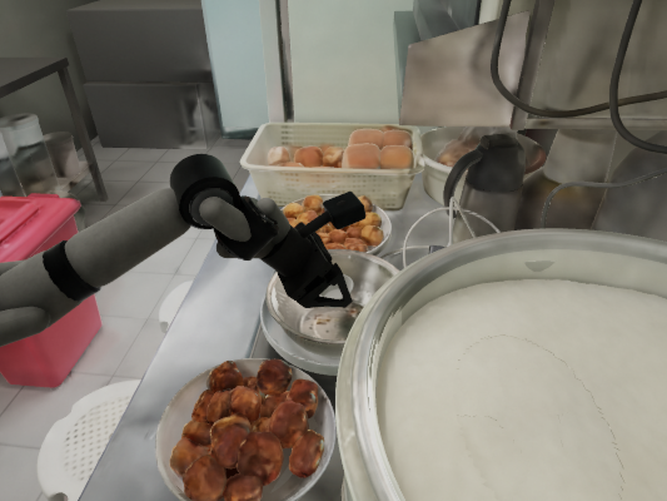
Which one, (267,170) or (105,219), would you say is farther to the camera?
(267,170)

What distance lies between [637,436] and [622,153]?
26.16 inches

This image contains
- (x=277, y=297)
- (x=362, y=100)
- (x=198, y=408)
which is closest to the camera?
(x=198, y=408)

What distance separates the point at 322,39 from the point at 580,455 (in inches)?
39.95

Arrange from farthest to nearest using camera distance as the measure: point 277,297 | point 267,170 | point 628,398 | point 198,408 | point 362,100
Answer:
point 362,100
point 267,170
point 277,297
point 198,408
point 628,398

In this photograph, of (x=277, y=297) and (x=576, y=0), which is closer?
(x=576, y=0)

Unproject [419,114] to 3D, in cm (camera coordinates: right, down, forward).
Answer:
(9.5, -15.1, 53.4)

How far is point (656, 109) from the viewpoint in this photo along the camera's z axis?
0.515 meters

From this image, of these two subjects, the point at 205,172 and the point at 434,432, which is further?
the point at 205,172

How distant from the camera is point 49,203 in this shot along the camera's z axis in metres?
1.619

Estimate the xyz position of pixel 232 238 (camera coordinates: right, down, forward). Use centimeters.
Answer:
(-10.8, -1.3, 50.2)

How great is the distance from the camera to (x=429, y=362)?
0.413 meters

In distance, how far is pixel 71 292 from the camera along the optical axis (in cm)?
47.3

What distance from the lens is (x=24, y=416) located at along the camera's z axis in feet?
5.162

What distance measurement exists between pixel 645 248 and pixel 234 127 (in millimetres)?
2073

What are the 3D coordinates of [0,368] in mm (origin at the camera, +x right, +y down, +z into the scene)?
(-1158, 411, 1615)

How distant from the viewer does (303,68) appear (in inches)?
45.39

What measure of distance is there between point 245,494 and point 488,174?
0.609 meters

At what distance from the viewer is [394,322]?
43.4 centimetres

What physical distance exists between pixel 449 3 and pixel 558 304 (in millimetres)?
522

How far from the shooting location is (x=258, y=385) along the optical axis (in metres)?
0.600

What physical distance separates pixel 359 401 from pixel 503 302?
0.229 meters

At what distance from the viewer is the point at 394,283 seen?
1.476 ft
